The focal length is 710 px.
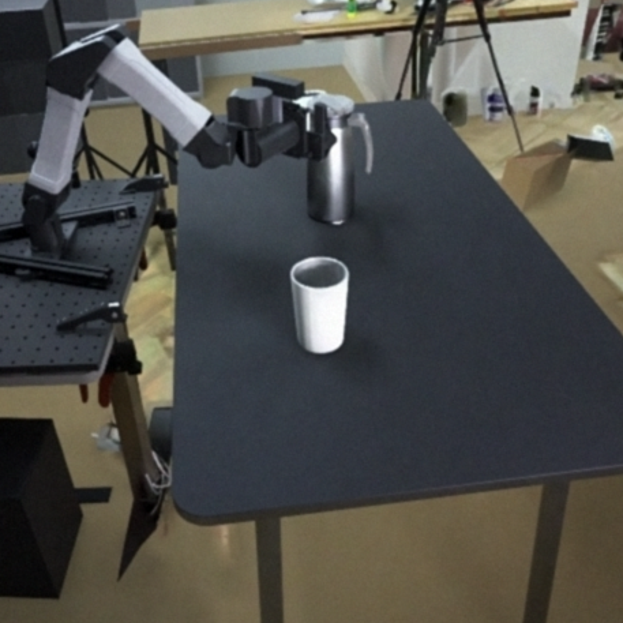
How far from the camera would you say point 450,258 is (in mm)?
1295

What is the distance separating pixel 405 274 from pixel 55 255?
0.644 m

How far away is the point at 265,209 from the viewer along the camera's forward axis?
1.457m

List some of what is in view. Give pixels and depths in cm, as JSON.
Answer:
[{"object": "white mug", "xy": [326, 292], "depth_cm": 101.4}]

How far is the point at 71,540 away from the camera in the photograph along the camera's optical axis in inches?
63.46

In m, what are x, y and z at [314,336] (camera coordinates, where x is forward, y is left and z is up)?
(1.068, -0.004, -0.036)

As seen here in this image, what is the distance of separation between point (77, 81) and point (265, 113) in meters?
0.299

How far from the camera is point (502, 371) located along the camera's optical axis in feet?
3.454

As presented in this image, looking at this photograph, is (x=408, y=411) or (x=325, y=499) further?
(x=408, y=411)

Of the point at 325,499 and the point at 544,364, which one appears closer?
the point at 325,499

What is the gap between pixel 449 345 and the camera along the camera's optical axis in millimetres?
1101

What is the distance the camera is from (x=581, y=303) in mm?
1180

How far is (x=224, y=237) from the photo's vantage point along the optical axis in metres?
1.369

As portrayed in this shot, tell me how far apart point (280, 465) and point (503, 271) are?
0.571 metres

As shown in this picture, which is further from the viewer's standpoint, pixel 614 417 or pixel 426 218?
pixel 426 218

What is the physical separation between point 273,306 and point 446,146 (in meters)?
0.735

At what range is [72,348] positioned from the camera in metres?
1.109

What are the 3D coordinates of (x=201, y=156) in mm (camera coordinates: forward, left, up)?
(1139, 180, 253)
